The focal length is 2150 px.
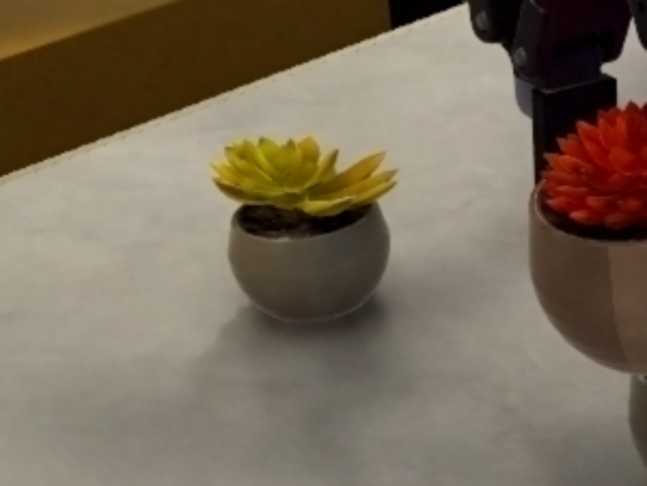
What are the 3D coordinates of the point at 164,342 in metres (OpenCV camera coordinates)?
(-0.059, 0.037, 0.806)

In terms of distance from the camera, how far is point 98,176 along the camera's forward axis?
3.190ft

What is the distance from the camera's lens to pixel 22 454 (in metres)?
0.739

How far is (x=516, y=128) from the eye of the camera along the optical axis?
959 millimetres

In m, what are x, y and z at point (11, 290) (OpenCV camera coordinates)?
(-0.126, 0.019, 0.868)

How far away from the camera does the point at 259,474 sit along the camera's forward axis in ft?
2.317

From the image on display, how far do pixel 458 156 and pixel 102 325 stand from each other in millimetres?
194

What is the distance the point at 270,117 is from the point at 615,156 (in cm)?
51.7

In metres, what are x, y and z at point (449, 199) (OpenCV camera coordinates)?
(0.052, -0.018, 0.895)

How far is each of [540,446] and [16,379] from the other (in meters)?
0.207

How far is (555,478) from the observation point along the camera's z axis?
680mm

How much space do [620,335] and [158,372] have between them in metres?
0.303

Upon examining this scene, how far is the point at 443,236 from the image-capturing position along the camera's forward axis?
86.1 centimetres

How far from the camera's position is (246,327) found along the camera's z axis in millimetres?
808

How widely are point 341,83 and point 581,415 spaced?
364 mm

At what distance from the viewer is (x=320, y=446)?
0.718m

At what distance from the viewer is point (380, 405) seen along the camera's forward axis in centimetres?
73.9
